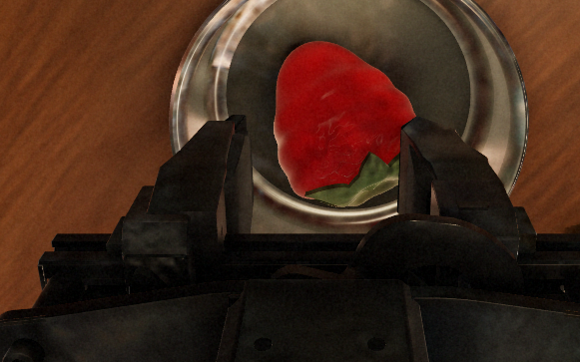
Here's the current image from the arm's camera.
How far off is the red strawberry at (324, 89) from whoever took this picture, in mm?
189 mm
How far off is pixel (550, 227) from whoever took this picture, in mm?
239 mm
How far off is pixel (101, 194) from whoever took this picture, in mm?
245 mm
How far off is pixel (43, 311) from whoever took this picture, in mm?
117 mm
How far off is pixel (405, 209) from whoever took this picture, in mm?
164 mm
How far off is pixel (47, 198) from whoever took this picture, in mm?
247 mm
